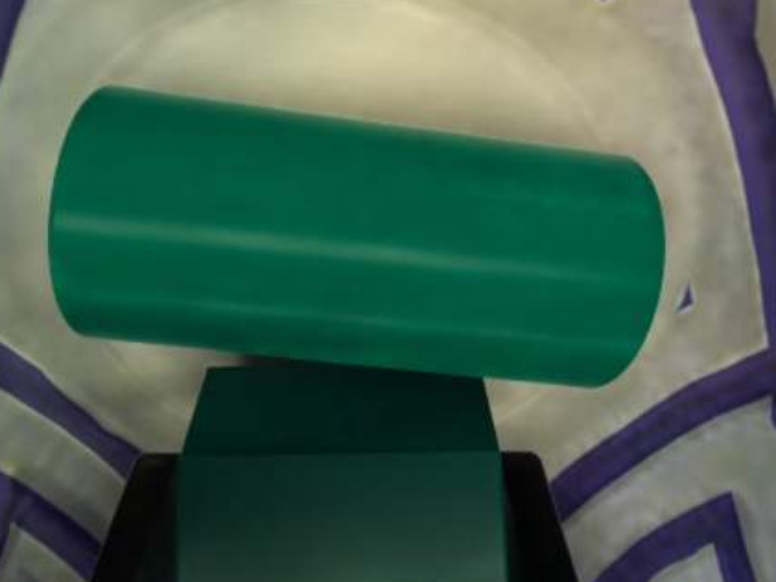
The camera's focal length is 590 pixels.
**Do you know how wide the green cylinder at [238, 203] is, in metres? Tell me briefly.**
The green cylinder at [238, 203] measures 0.026 metres across.

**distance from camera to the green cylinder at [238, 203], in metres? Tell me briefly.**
From the viewpoint of this photo, the green cylinder at [238, 203] is 0.055 metres away.

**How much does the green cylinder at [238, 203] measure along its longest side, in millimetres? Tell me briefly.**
The overall length of the green cylinder at [238, 203] works out to 59 millimetres.

